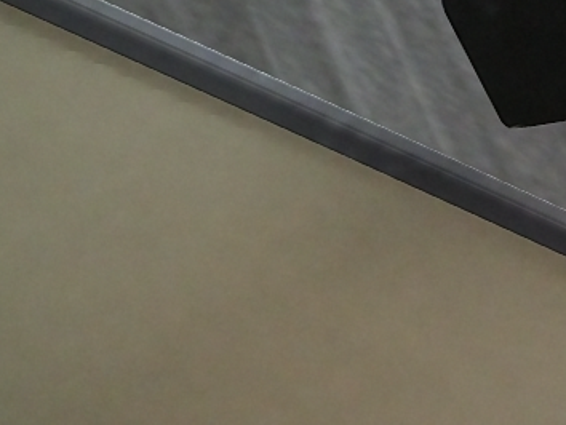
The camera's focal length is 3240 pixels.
I need to know if the spot at (453,282) is closer than 80 centimetres to the camera. Return a boolean.
=> True
the camera and the spot at (117,37) less than 90 centimetres apart? Return a boolean.
=> True
What's the range from the camera to the spot at (259,337)?
=> Around 51.4 centimetres
What's the depth to the spot at (143,409)?
=> Around 52.1 centimetres
Could you estimate how far the spot at (34,250) is from the camera?
=> Around 51.3 centimetres
How far back from the lens is the spot at (231,190)?
=> Around 50.5 centimetres
